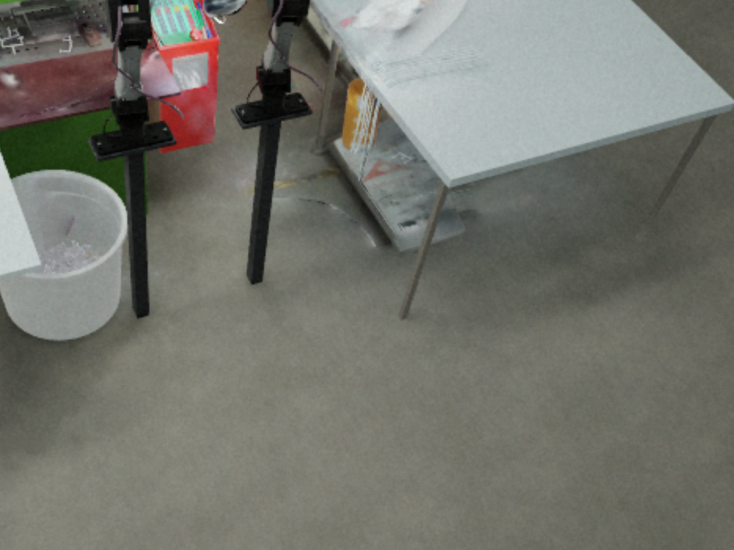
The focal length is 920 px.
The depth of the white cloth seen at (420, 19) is 302 cm.
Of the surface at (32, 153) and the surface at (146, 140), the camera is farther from the surface at (32, 153).
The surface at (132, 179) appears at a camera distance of 249 cm.
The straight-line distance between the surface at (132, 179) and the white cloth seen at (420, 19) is 113 cm.
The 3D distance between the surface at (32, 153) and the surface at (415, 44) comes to 123 cm.
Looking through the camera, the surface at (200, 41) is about 278 cm away.
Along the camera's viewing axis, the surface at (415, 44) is 293 cm out.
